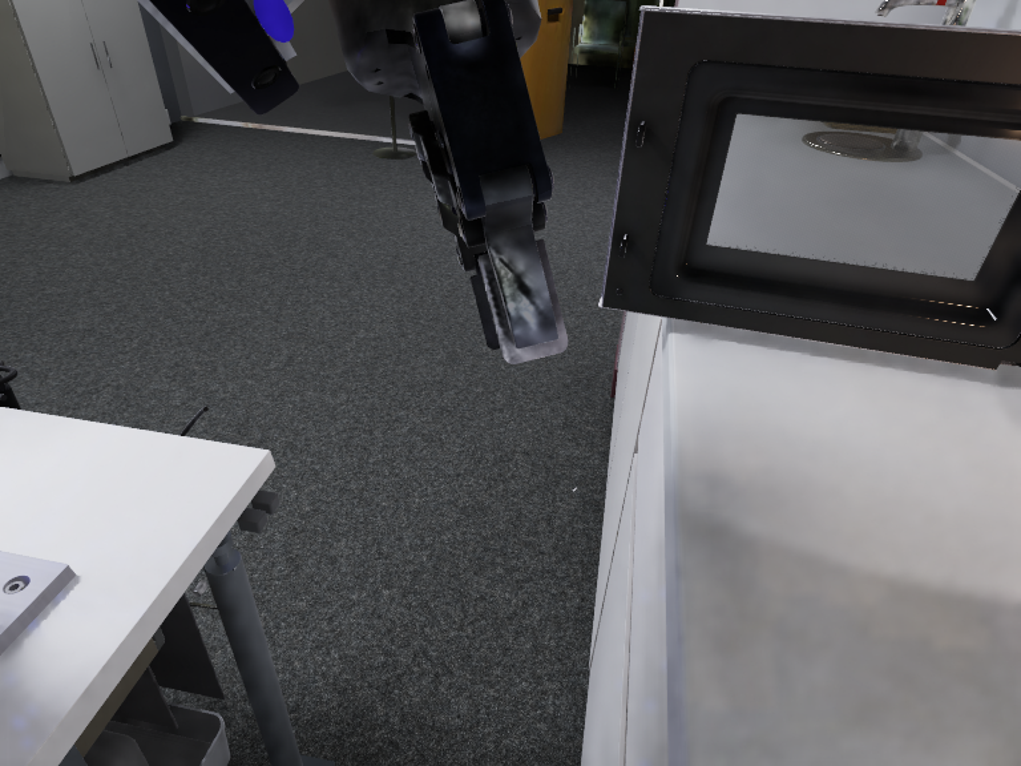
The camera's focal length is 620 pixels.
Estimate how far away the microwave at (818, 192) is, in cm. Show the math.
True size ≈ 24.5 cm
Endpoints: (809, 340), (829, 17)
Apparent size = √((829 − 809)² + (340 − 17)²) = 324 px
Depth = focal length × true size / apparent size = 620 × 24.5 / 324 = 46.9 cm
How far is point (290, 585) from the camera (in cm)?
138.4
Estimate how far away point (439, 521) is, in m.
1.559
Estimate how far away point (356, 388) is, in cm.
201.9
